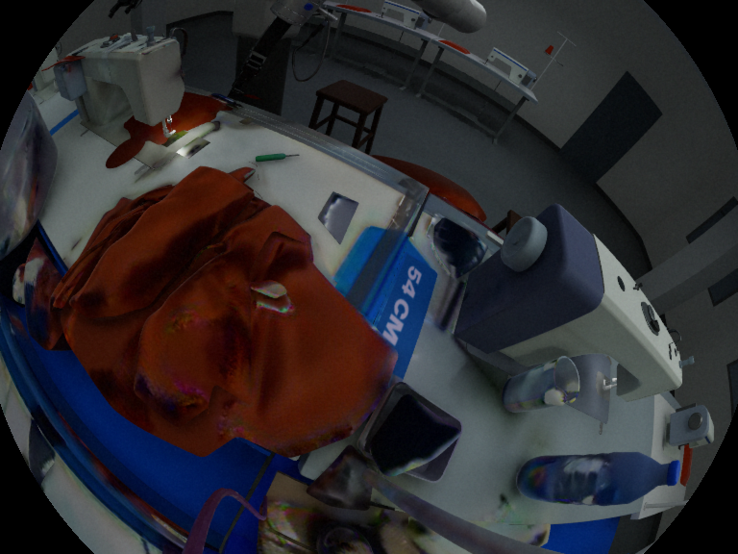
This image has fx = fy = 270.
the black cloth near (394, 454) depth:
245 mm
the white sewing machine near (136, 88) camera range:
255 mm
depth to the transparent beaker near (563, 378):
309 mm
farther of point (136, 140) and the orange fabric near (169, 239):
point (136, 140)
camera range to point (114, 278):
200 mm
